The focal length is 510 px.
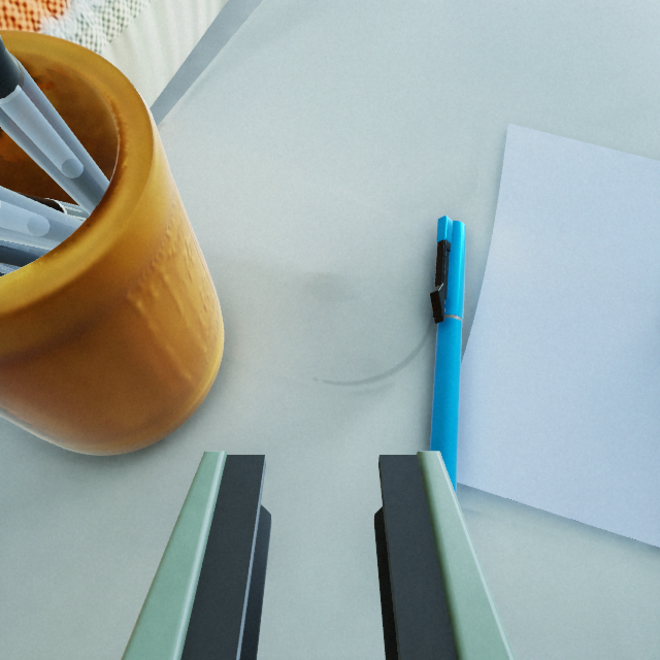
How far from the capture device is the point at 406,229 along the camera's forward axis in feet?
0.86

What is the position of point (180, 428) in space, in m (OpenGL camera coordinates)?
(-0.062, -0.041, -0.211)

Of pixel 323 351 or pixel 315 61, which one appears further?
pixel 315 61

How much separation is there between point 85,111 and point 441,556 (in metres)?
0.16

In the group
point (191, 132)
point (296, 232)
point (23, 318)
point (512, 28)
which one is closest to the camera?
point (23, 318)

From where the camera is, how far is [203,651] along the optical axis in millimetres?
70

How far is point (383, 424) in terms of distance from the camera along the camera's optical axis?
0.706ft

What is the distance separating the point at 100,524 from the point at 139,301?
0.345 feet

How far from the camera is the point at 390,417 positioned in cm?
21.7

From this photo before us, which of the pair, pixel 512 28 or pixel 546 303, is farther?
pixel 512 28

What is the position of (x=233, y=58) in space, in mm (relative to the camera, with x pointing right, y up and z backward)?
(-60, 168, -314)

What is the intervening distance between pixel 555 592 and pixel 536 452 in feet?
0.17

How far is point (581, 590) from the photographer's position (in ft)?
0.62

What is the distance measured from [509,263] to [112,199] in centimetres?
19.1

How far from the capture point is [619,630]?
0.605 ft

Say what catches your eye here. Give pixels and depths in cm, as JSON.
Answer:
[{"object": "blue pen", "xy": [444, 411], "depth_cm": 20.7}, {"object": "clear pen", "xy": [41, 142], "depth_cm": 9.4}]

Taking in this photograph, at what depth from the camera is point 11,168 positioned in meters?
0.18

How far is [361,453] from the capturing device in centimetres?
20.9
